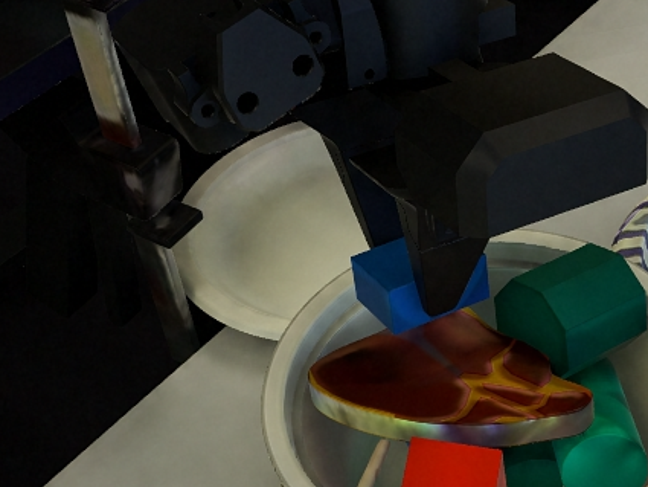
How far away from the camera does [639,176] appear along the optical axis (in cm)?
36.9

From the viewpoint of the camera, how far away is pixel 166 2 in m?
0.405

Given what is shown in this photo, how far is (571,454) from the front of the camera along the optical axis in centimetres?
45.3

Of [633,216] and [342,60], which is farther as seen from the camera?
[633,216]

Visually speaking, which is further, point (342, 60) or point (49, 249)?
point (49, 249)

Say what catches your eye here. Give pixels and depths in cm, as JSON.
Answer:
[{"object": "green block", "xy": [596, 316], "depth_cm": 46.7}]

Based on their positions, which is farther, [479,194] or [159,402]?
[159,402]

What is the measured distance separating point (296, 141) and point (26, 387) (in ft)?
3.474

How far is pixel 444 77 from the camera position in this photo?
39.5 centimetres

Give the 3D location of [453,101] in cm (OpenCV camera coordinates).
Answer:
(3.5, -3.8, 36.5)

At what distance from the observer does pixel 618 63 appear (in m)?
0.693

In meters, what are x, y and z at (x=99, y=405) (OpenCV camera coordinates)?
(-0.259, 0.187, 1.601)

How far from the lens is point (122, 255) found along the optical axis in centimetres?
59.0

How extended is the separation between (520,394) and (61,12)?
0.222 m

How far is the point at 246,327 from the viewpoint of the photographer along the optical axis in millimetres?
567

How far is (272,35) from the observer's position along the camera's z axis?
1.184ft

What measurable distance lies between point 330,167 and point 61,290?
0.454 feet

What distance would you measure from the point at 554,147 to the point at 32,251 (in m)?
0.328
